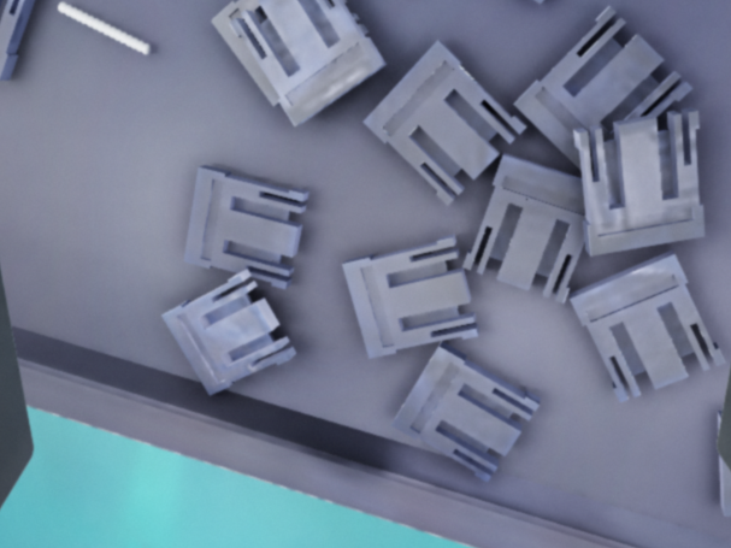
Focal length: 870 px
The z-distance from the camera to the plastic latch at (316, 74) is 0.149 meters.
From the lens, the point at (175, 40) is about 0.160 meters away.
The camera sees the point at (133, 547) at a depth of 0.204 meters.
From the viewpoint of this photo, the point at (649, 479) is 0.160 meters away.
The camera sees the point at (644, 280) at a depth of 0.148 meters.
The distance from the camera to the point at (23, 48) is 0.166 meters.
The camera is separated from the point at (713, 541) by 0.159 meters.
